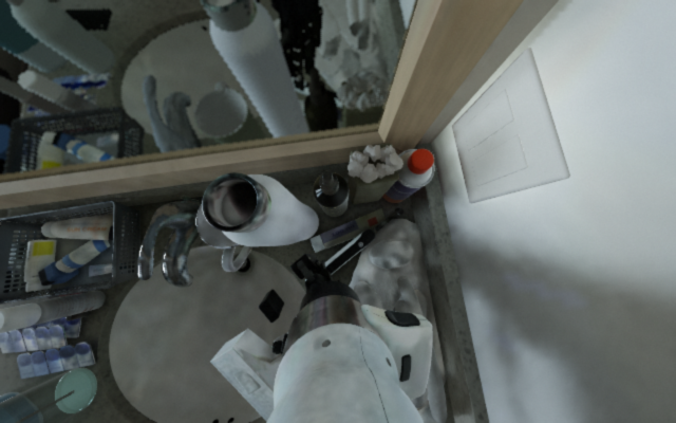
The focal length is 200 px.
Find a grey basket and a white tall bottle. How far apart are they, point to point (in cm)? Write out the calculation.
Grey basket: pixel (114, 252), depth ≈ 35.2 cm
White tall bottle: pixel (268, 210), depth ≈ 17.3 cm
Offset across the image ≈ 34.4 cm
Depth offset = 35.2 − 17.3 = 17.9 cm
Straight-line distance = √(offset across the image² + depth offset²) = √(34.4² + 17.9²) = 38.8 cm
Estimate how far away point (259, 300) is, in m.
0.533
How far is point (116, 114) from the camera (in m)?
0.192
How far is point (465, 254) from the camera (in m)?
0.287
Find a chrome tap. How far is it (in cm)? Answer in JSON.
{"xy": [171, 217], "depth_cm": 32.0}
